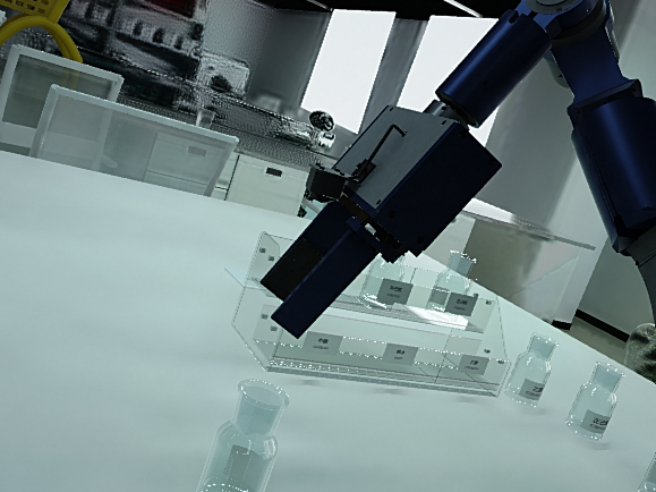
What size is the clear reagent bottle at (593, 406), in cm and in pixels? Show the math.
Actual size ≈ 9.5 cm
Edges: (581, 435), (611, 365)
Size in the image = sqrt((611 - 581)^2 + (435 - 365)^2) = 76 px
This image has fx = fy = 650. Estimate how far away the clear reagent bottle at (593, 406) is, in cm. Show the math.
Depth = focal length * actual size / size in the image = 650 * 9.5 / 76 = 81.2 cm
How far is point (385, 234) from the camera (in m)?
0.447
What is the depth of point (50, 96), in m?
1.454
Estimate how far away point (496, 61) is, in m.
0.467
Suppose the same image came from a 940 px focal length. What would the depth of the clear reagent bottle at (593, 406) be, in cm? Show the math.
Depth = focal length * actual size / size in the image = 940 * 9.5 / 76 = 117.5 cm
